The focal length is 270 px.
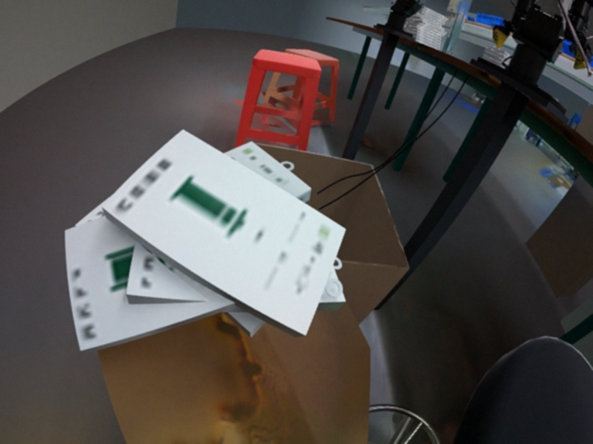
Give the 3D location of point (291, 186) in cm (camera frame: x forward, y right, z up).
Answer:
(19.8, -0.4, 2.6)

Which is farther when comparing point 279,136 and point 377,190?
point 279,136

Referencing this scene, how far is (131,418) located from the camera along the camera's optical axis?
0.108m

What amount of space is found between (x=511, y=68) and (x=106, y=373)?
24.50 inches

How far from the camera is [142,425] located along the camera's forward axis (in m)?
0.109

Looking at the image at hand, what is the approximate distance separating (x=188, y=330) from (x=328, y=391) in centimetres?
13.9

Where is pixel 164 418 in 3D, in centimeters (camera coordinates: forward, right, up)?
(12.2, -8.1, -12.1)

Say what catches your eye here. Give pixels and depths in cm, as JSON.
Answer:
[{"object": "red stool", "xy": [303, 65], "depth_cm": 96.2}, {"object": "orange stool", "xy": [320, 60], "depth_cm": 135.8}]

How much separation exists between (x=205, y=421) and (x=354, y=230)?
2.351 ft

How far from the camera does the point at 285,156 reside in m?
0.720

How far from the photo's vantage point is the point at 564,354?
16.7cm

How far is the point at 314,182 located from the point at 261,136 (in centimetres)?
50.0

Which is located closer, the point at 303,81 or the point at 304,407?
the point at 304,407

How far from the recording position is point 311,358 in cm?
24.1

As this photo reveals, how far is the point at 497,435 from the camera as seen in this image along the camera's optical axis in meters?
0.114

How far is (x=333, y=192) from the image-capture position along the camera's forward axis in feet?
2.662

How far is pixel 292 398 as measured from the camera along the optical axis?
190mm

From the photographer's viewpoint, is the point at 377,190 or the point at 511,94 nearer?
the point at 511,94
